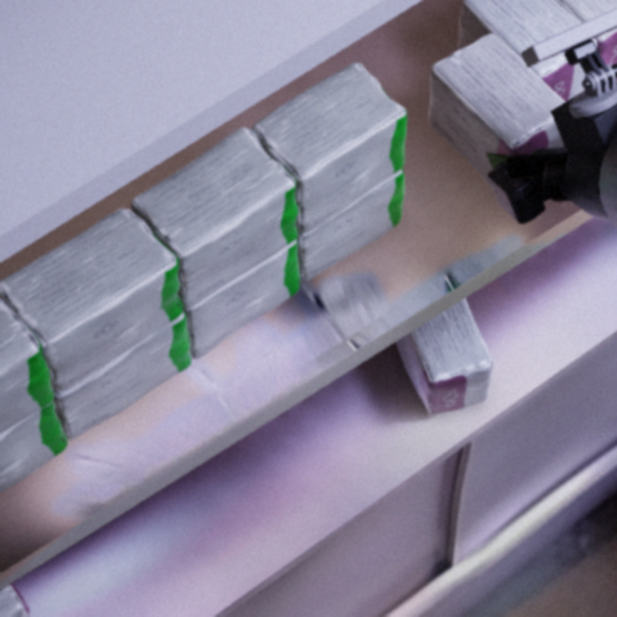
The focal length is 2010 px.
To fit around the white pack at (336, 157), the fingers should spread 0.09 m.
The photo places the white pack at (336, 157) at a depth of 1.40 m.
